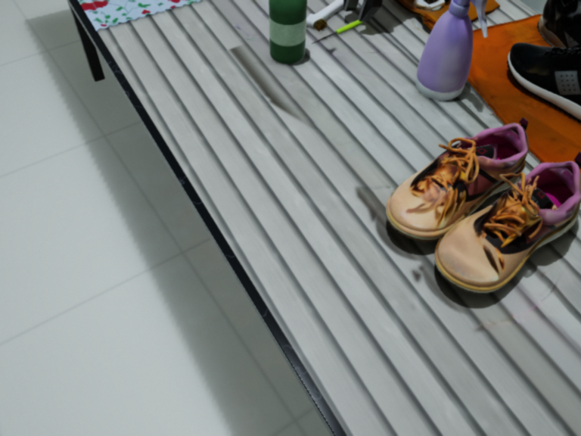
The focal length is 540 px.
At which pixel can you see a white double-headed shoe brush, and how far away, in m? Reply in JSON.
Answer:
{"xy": [319, 18], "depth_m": 1.037}

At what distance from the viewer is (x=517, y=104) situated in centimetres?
91.0

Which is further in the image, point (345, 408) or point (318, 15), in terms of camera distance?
point (318, 15)

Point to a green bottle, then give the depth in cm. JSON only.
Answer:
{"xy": [289, 32], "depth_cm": 91.8}

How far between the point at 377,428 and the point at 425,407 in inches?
2.33

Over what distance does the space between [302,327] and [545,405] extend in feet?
0.93

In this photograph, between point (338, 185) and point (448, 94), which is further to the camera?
point (448, 94)

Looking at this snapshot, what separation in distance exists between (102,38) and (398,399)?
816 millimetres

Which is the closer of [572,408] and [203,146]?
[572,408]

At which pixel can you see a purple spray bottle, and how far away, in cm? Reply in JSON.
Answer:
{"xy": [448, 33], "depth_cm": 83.5}

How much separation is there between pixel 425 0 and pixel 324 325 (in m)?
0.73

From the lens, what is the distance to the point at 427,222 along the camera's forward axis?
69.8cm

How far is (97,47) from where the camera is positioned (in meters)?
1.01

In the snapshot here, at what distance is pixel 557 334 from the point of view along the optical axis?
0.65 meters

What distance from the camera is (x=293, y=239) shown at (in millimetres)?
733

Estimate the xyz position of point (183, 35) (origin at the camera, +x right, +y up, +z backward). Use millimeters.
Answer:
(-200, 340, -1021)

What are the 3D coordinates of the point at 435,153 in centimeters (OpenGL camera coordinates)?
(22.5, 10.0, -83.9)

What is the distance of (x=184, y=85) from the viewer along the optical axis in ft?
3.06

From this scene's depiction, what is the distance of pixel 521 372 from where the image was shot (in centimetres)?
62.0

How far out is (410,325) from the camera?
65.6cm
